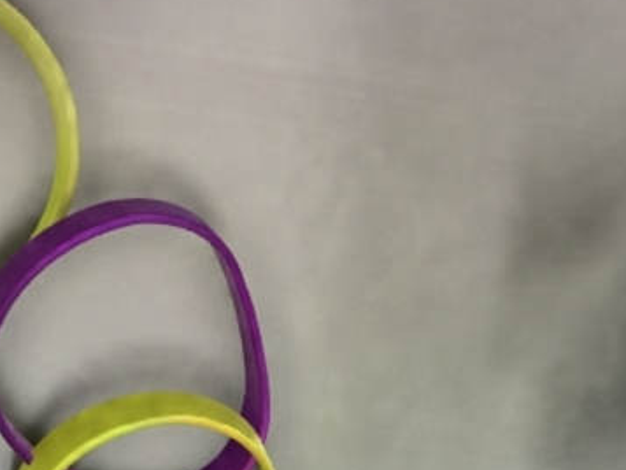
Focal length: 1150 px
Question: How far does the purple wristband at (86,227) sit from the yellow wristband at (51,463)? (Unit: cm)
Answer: Just about 4.8 cm.

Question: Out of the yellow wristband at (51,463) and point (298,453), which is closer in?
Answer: The yellow wristband at (51,463), by the look of it.

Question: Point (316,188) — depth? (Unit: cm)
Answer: It's about 25.6 cm away.

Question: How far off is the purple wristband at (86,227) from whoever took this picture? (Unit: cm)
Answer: Looks like 20.9 cm.

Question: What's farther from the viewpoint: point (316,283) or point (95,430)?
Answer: Probably point (316,283).

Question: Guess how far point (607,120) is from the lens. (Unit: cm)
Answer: I'd estimate 27.9 cm.

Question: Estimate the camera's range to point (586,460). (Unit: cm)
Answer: Point (586,460) sits about 28.8 cm away.

